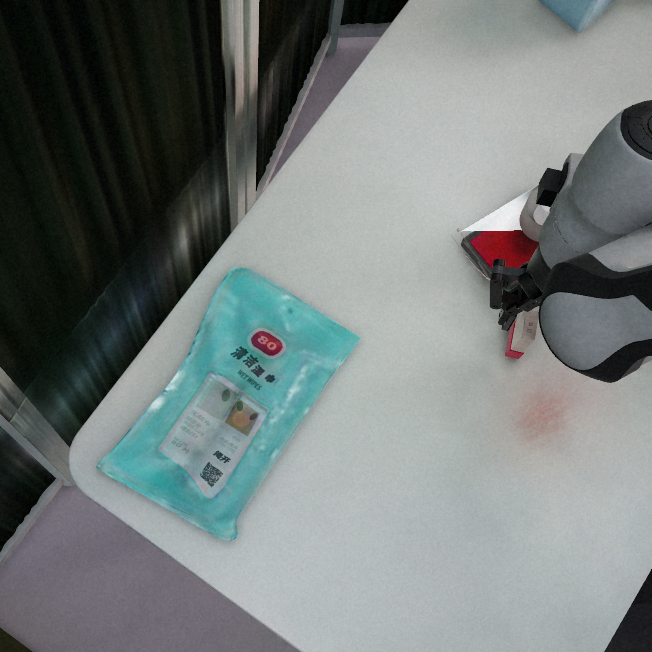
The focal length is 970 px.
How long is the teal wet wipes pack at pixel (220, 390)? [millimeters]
279

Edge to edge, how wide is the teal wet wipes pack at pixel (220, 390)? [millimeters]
144

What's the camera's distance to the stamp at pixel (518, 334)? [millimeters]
1044

